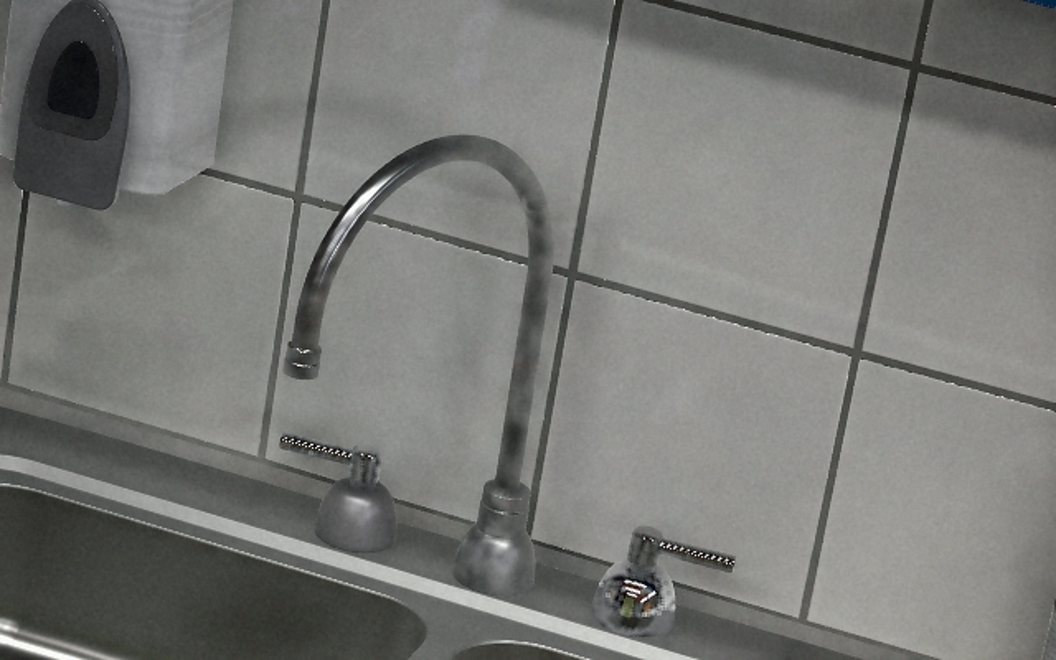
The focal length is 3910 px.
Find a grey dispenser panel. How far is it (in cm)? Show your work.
Pixel: (76, 70)
Edge pixels: (24, 93), (130, 110)
Apparent size = √((130 − 24)² + (110 − 93)²) = 107 px
Real size ≈ 7.5 cm
Distance from the camera = focal length × real size ÷ apparent size = 3910 × 7.5 ÷ 107 = 274.1 cm
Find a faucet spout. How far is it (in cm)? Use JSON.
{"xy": [533, 324], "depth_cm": 256.9}
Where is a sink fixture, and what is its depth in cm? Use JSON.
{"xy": [370, 461], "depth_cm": 263.8}
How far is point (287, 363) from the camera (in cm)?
242.5
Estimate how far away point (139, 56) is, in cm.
259.5
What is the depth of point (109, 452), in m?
2.731
